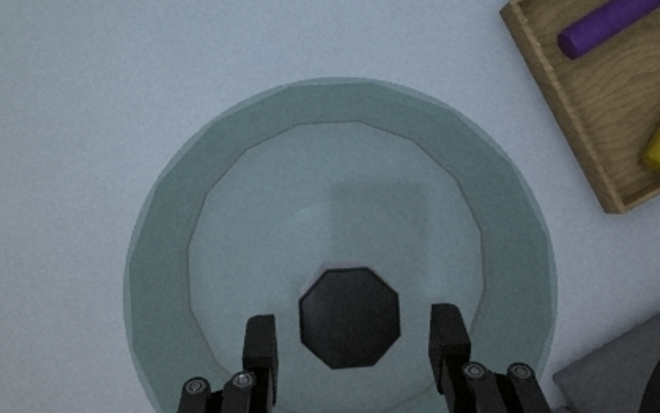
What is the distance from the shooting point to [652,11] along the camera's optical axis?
0.31 meters

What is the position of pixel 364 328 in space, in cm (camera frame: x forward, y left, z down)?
(17.9, -1.0, 3.6)

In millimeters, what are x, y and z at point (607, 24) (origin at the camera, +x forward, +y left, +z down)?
(294, -136, -89)

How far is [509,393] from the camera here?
14.8cm

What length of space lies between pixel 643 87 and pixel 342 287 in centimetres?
22.3

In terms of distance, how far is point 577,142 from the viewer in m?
0.30

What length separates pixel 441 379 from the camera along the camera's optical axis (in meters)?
0.16

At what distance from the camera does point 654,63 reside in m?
0.31

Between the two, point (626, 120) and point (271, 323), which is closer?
point (271, 323)

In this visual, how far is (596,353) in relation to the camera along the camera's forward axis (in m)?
0.31

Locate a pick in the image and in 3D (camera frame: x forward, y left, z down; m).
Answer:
[615, 21], at (0.294, -0.140, -0.091)

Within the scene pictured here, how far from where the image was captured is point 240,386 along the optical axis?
5.81 inches

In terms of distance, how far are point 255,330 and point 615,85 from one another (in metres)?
0.24

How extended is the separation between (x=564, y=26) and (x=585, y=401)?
0.19 m

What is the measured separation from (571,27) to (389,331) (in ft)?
0.66

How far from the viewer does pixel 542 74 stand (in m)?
0.30

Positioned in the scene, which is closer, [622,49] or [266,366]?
[266,366]
